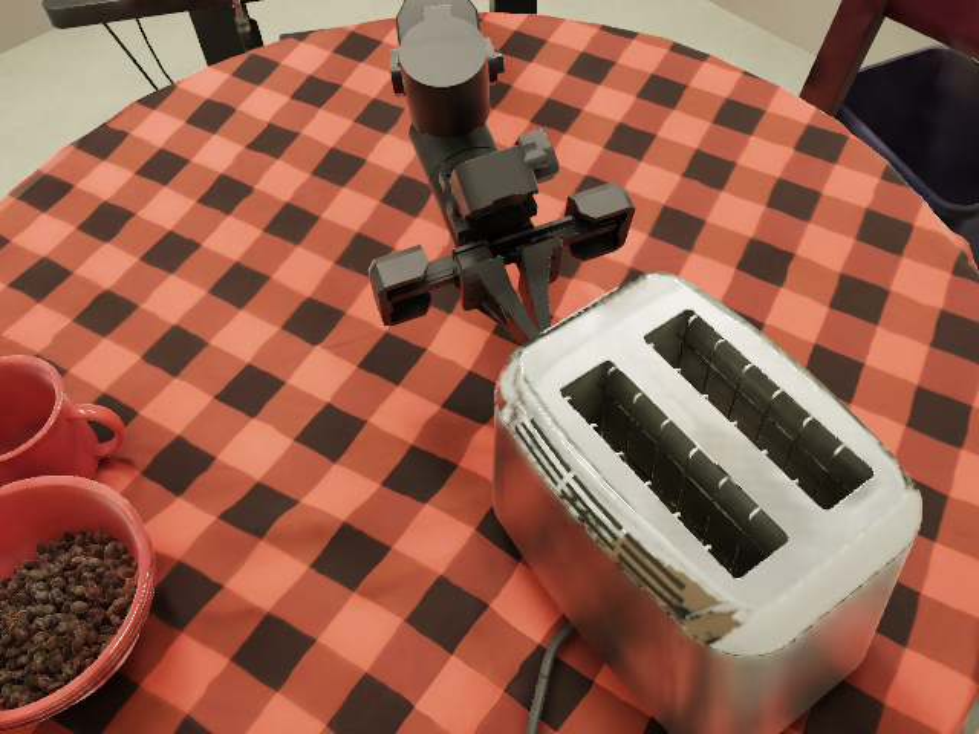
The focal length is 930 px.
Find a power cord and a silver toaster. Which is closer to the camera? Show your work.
Power cord: at (539, 702), depth: about 58.2 cm
Silver toaster: at (750, 520), depth: about 47.1 cm
Depths: 47.1 < 58.2
Closer to the camera: silver toaster
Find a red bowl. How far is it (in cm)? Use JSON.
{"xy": [98, 509], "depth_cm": 63.2}
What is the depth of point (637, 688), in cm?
55.0
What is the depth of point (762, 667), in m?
0.44
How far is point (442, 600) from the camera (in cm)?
63.0
